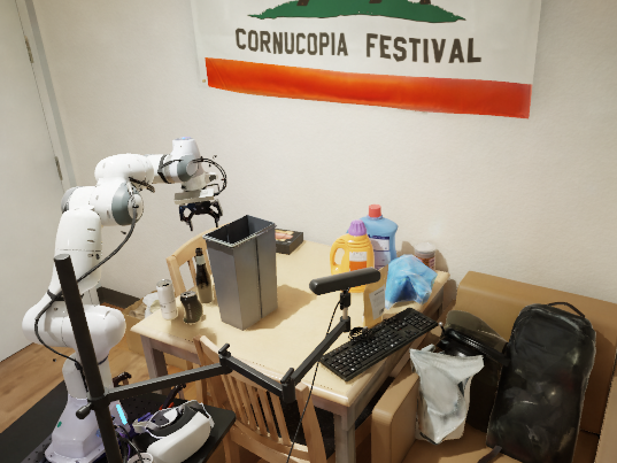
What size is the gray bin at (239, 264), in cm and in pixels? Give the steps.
True size ≈ 38.0 cm
Edge pixels: (236, 219), (259, 320)
Size in the image = √((259 - 236)² + (320 - 219)²) = 104 px
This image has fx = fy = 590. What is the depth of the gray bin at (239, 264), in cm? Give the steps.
Depth = focal length × true size / size in the image = 590 × 38.0 / 104 = 215.6 cm
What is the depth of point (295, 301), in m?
2.288
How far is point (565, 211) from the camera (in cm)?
218.0
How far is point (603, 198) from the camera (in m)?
2.097
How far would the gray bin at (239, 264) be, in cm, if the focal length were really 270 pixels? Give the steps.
Depth = focal length × true size / size in the image = 270 × 38.0 / 104 = 98.7 cm
